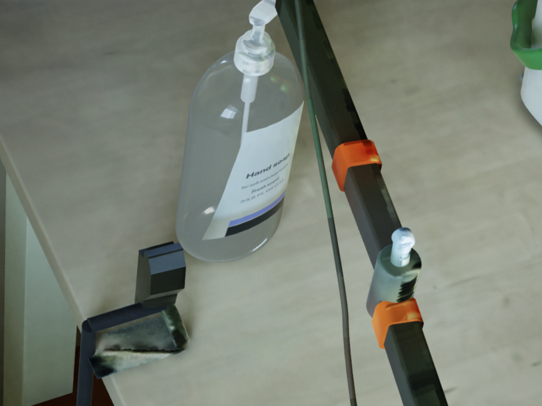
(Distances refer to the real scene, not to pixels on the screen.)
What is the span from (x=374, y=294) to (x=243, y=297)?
42.8 cm

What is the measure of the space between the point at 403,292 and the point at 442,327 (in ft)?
1.448

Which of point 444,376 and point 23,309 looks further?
point 23,309

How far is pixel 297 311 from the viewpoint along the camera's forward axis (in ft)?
5.173

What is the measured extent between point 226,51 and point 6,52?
0.623 ft

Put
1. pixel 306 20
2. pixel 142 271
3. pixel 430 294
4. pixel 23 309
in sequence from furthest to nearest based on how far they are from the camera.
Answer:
pixel 23 309, pixel 430 294, pixel 142 271, pixel 306 20

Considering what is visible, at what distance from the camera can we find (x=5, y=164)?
165.4 cm

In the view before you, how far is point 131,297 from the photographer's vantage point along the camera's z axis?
1.567 m

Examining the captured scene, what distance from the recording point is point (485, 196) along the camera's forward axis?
1.668 metres

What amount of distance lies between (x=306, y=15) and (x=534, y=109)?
0.501m

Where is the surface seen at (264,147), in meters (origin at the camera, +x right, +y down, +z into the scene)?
(-0.005, -0.041, 1.478)

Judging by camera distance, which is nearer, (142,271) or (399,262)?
(399,262)

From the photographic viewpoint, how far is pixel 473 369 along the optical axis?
156.3 cm

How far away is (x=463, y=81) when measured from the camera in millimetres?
1742

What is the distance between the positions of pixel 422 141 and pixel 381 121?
40 millimetres

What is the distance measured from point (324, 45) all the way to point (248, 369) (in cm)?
37.7

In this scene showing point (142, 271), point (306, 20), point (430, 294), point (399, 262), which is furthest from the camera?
point (430, 294)

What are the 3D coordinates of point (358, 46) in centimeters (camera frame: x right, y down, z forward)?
(7.7, -13.7, 175.3)

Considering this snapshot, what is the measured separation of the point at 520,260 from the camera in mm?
1632

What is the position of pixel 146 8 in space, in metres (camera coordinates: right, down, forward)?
(-0.110, -0.171, 1.751)

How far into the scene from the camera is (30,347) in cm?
212.7

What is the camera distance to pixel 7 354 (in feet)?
7.250

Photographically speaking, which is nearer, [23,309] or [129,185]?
[129,185]
